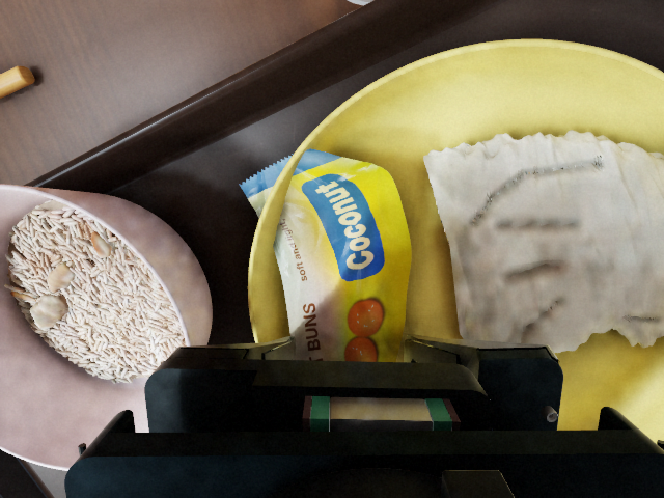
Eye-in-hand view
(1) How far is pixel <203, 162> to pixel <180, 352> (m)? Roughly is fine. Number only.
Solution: 0.10
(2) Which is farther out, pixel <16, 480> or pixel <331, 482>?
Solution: pixel <16, 480>
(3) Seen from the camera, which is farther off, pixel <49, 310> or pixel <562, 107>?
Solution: pixel <49, 310>
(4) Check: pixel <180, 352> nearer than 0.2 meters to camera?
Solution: yes
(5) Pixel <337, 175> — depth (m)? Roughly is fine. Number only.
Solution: 0.14
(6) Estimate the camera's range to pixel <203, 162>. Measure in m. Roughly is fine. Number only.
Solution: 0.17
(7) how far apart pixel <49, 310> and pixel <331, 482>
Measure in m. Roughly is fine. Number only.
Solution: 0.17
